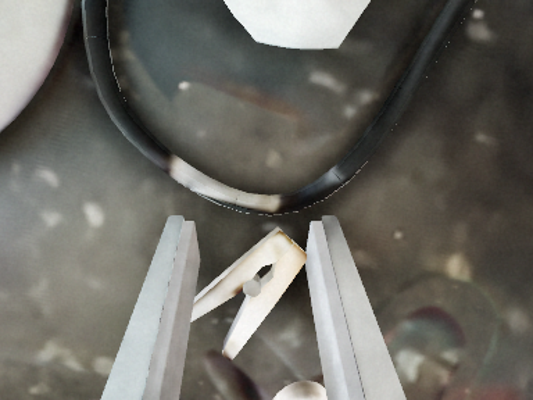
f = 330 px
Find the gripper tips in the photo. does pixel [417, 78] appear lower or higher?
higher
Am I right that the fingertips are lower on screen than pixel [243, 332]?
no
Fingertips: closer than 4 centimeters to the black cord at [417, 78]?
no
